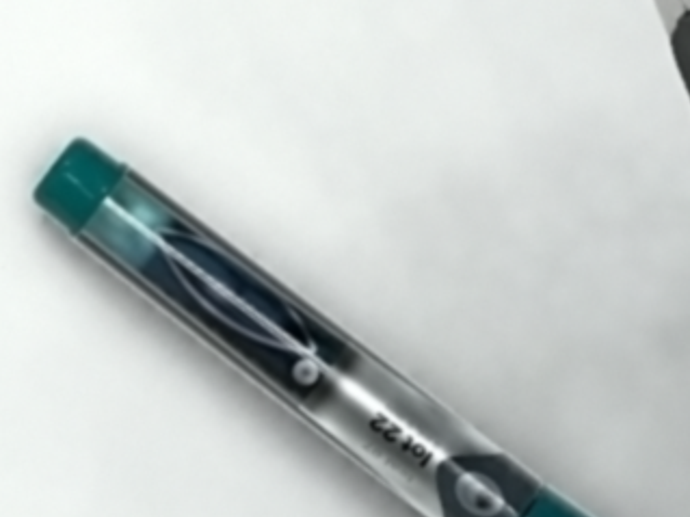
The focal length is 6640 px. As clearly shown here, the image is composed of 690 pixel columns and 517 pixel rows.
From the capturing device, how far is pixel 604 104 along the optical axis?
111.3 centimetres

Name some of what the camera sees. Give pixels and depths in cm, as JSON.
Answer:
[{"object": "teal marker", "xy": [239, 325], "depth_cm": 108.1}]

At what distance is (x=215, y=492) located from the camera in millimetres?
1093

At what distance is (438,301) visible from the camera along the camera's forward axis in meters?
1.10

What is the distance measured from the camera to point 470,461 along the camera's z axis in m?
1.08

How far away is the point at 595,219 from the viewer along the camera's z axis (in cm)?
111.0

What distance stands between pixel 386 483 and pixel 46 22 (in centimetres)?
9.5

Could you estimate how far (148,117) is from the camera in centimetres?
109.8

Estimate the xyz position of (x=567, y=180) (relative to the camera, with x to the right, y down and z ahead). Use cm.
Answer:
(3.7, -1.3, 111.0)

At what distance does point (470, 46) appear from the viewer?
1.11 metres

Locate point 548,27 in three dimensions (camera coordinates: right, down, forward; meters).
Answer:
(0.034, -0.039, 1.112)

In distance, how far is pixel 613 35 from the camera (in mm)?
1114
